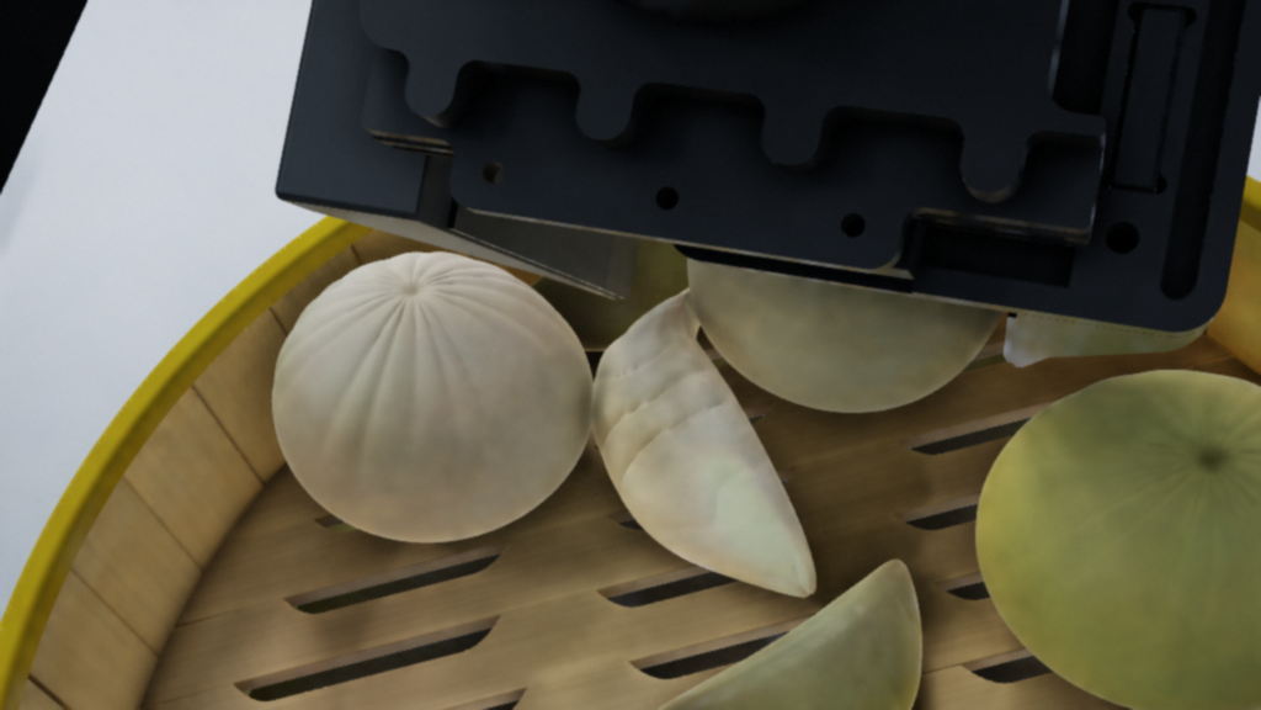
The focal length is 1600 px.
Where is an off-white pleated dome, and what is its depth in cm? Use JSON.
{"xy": [431, 379], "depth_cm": 24.2}
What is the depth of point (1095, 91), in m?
0.171
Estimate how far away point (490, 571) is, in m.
0.267
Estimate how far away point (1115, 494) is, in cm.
21.4
